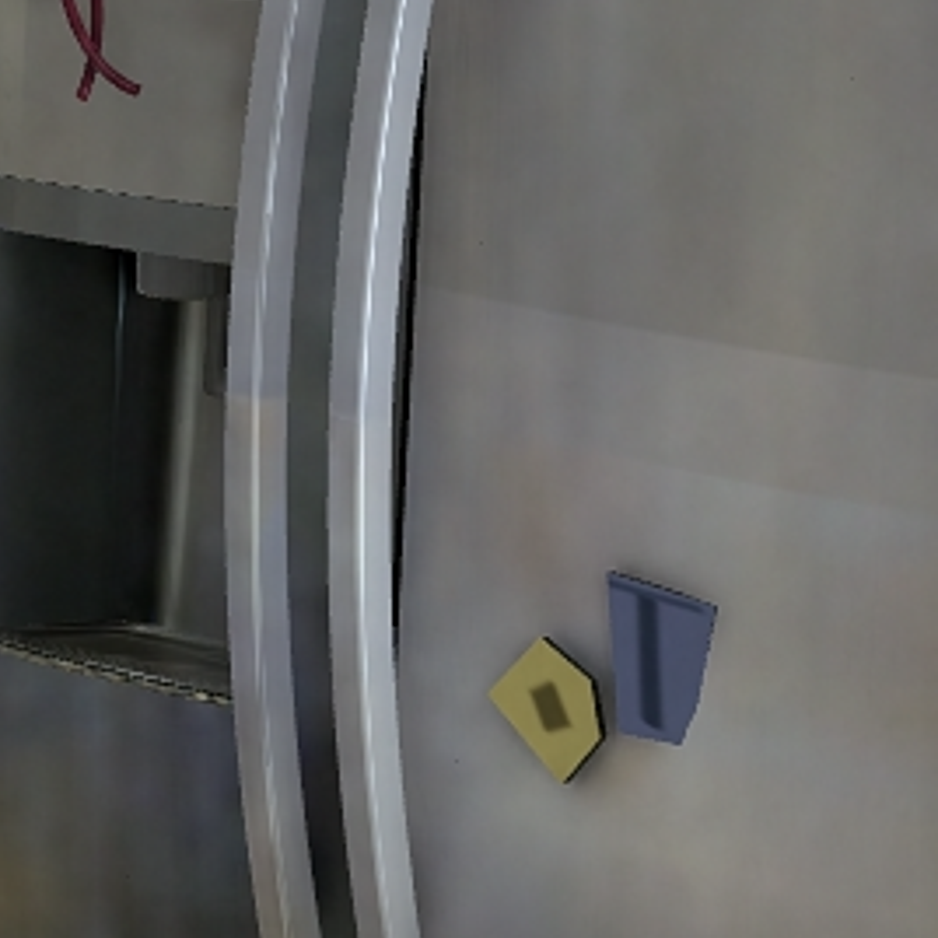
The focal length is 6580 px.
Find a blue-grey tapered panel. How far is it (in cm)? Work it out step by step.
Pixel: (659, 712)
Endpoints: (633, 734), (662, 588)
Span in pixels = √((662 − 633)² + (734 − 588)²) = 149 px
Real span ≈ 7.7 cm
Distance from the camera = focal length × real span ÷ span in pixels = 6580 × 7.7 ÷ 149 = 340.0 cm
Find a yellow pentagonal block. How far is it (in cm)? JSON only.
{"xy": [561, 712], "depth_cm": 328.9}
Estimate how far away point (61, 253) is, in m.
3.751
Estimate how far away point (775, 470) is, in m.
3.171
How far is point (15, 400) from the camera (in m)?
3.747
